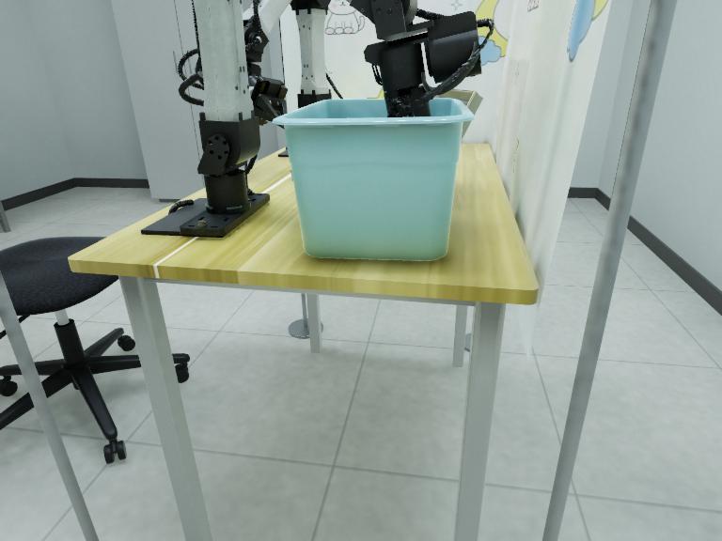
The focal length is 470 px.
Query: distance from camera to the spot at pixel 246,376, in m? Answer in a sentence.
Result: The distance from the camera to the spot at pixel 246,376 is 1.59 metres.
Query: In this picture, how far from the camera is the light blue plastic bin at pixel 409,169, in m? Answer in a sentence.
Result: The image puts the light blue plastic bin at pixel 409,169 at a depth of 0.52 metres.
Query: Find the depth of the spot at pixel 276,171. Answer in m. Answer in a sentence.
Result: As far as I can tell, the spot at pixel 276,171 is 1.08 metres from the camera.
